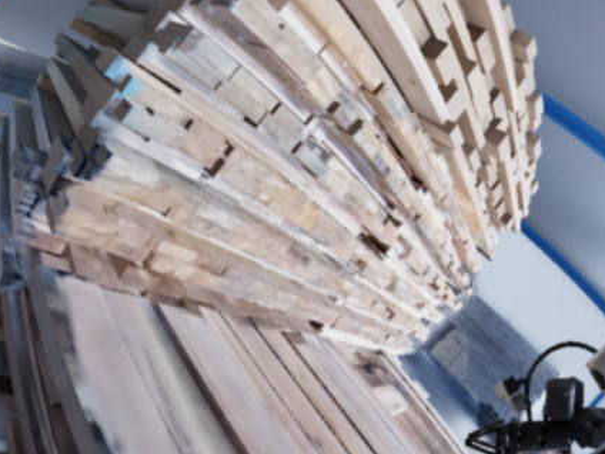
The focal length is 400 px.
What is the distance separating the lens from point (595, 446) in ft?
1.637

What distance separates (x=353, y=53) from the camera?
1.283 feet

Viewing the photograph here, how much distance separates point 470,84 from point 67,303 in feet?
1.833

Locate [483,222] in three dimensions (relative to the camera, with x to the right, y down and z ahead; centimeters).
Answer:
(40.2, -2.4, 83.5)

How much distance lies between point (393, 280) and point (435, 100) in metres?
0.353

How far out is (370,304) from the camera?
0.735 metres

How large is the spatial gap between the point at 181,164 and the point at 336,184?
0.183m

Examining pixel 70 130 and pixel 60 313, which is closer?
pixel 60 313

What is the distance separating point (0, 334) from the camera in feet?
1.020

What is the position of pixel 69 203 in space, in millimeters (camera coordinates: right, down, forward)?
(-193, -26, 295)

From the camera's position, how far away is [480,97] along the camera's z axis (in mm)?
559

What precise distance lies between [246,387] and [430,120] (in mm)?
437

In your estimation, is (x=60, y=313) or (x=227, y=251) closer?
(x=60, y=313)

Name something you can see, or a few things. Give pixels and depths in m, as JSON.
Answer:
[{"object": "wooden slat", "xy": [411, 386], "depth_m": 0.850}]

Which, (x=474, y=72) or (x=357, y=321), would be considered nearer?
(x=474, y=72)

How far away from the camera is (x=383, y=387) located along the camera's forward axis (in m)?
0.742

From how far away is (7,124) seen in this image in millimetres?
576

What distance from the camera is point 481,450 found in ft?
1.934
